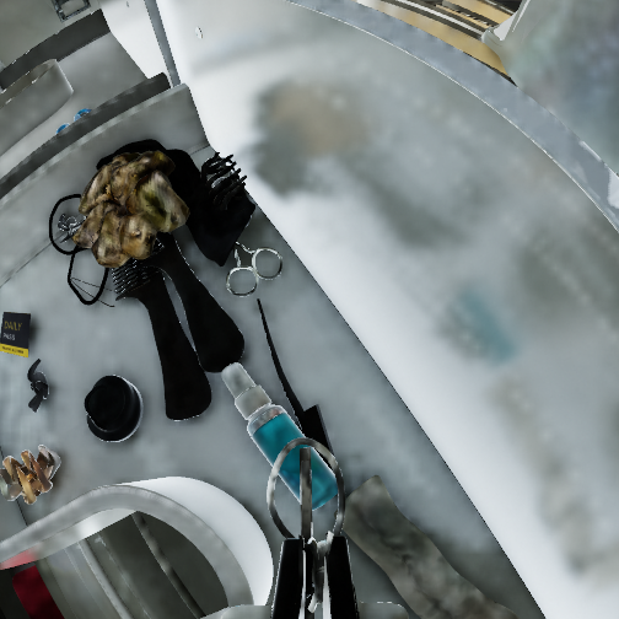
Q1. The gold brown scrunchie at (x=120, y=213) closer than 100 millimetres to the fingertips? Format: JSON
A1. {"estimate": false}

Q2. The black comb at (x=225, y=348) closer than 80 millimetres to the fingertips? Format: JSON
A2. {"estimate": false}

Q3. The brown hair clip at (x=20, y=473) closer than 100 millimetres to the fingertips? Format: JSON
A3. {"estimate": false}

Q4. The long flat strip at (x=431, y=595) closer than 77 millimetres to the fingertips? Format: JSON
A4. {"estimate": false}

